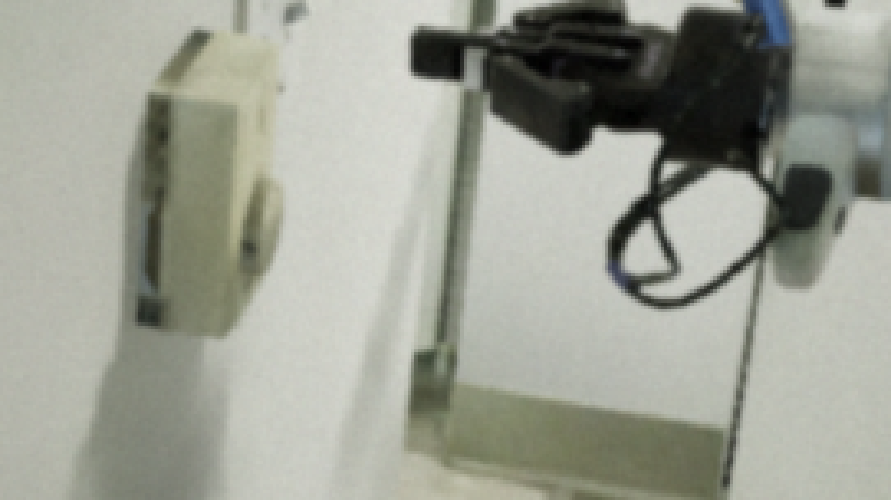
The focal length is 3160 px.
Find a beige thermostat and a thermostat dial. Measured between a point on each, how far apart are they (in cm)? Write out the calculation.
Beige thermostat: at (202, 231), depth ≈ 134.7 cm
Thermostat dial: at (258, 208), depth ≈ 136.0 cm
Gap in the image plane ≈ 2.4 cm
Depth gap = 136.0 - 134.7 = 1.3 cm
Total distance = √(gap in the image plane² + depth gap²) = √(2.4² + 1.3²) = 2.7 cm
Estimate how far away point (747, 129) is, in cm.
146.9
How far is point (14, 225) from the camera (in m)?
1.165
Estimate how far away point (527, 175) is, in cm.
331.2
